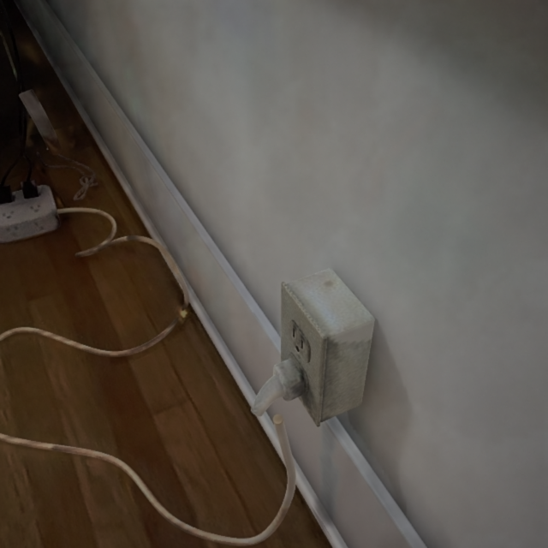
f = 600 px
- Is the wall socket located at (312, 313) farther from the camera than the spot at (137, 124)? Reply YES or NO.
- NO.
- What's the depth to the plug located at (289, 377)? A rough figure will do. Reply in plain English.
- Maybe 46cm.
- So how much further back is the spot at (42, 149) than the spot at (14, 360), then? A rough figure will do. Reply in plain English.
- Around 42cm, I think.
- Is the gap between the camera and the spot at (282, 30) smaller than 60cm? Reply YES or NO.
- YES.
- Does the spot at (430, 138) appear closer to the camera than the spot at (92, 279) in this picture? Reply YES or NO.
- YES.
